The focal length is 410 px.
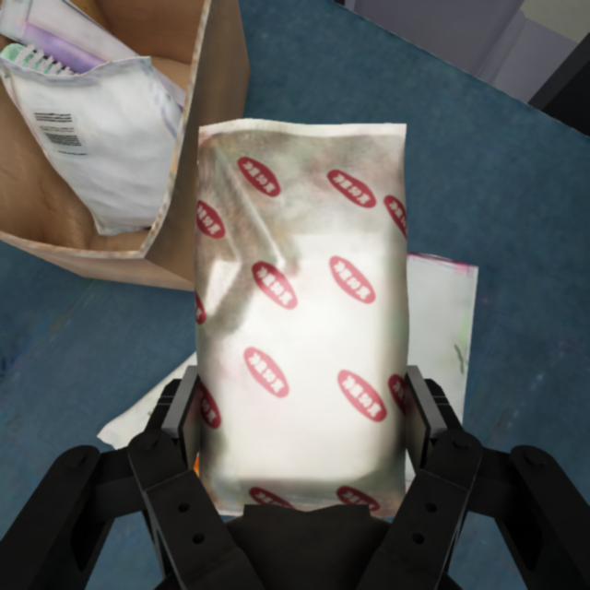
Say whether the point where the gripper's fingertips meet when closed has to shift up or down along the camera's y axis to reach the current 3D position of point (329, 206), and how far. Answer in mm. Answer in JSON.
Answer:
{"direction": "up", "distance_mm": 68}

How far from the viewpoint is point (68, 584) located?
0.098m

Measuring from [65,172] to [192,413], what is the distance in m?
0.244

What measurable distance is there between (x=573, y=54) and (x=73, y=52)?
1.982ft

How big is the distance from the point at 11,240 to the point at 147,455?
0.170 m

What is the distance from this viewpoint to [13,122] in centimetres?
27.8

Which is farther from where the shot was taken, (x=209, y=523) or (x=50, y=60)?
(x=50, y=60)

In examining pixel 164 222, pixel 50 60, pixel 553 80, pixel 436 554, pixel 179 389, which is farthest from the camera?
pixel 553 80

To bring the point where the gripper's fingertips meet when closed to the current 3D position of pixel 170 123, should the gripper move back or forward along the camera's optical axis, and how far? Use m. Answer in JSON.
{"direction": "forward", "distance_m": 0.094}

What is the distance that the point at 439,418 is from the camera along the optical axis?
5.14 inches

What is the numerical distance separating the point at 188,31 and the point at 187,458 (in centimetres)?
37.7

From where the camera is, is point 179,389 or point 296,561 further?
point 179,389

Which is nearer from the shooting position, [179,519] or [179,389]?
[179,519]

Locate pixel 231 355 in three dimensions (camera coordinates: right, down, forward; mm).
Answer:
(-22, 21, 146)

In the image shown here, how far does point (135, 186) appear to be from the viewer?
1.003ft

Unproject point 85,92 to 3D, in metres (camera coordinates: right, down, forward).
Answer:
(-0.123, -0.119, 0.243)

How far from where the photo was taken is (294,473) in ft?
0.460

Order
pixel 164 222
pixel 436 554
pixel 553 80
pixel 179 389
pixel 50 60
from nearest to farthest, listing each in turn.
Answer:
pixel 436 554 < pixel 179 389 < pixel 164 222 < pixel 50 60 < pixel 553 80

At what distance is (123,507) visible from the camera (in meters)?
0.118

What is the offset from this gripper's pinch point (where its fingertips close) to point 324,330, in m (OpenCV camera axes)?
(0.008, -0.022, -0.021)

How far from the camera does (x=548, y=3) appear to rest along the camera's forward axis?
1.296 metres

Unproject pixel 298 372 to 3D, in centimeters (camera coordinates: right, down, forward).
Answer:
(0.1, 2.7, 14.4)

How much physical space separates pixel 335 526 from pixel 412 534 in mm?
18

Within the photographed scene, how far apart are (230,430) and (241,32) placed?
1.128 ft

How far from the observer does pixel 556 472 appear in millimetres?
110

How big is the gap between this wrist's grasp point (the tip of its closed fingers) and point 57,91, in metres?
0.221

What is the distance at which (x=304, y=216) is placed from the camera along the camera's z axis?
0.155 meters
